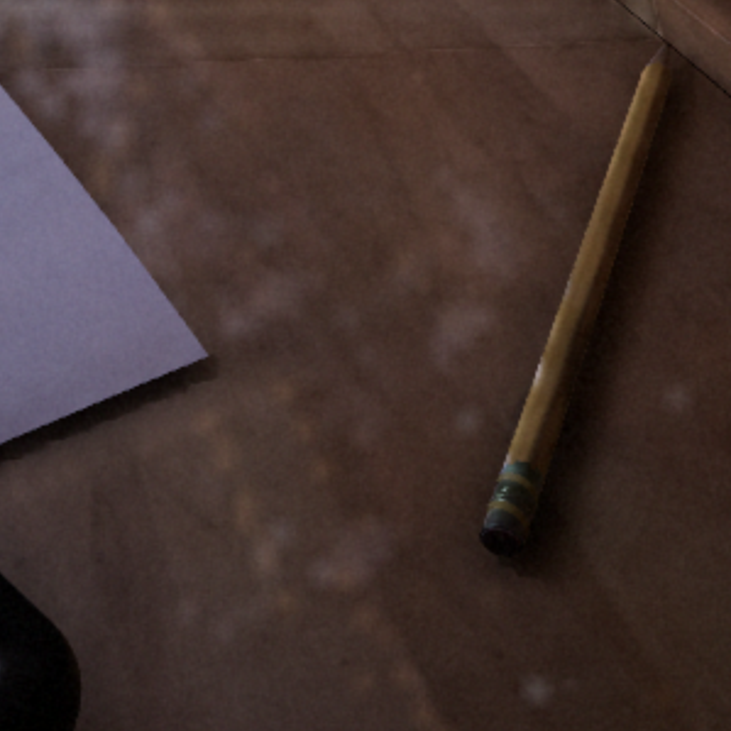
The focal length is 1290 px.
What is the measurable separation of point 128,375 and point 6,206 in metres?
0.07

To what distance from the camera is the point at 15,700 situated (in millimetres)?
134

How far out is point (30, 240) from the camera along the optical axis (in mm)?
282

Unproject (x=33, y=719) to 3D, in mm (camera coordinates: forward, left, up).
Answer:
(134, 33, -36)

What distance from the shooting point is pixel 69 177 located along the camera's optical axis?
30.0cm

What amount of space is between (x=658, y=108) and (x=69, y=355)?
0.15m

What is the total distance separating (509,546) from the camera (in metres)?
0.21

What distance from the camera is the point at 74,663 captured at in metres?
0.14

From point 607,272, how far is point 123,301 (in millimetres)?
98

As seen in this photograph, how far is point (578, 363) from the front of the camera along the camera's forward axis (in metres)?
0.24

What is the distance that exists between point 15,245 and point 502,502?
0.13 m

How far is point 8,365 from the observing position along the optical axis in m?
0.25

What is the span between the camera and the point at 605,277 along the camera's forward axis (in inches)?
10.00

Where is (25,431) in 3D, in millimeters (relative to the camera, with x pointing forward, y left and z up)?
(237, 61, -12)
